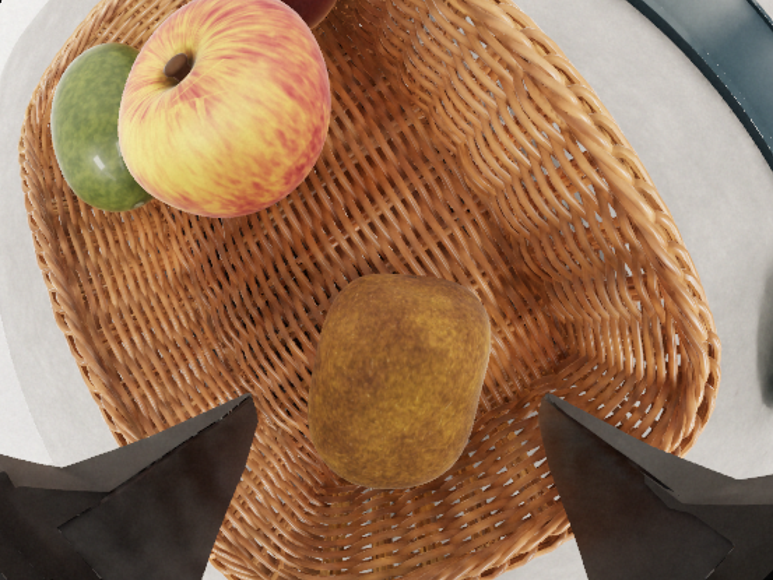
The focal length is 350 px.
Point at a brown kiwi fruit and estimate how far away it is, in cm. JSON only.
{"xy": [436, 351], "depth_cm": 8.4}
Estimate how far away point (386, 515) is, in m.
0.121
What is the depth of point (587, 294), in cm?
10.8
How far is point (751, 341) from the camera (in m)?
0.139
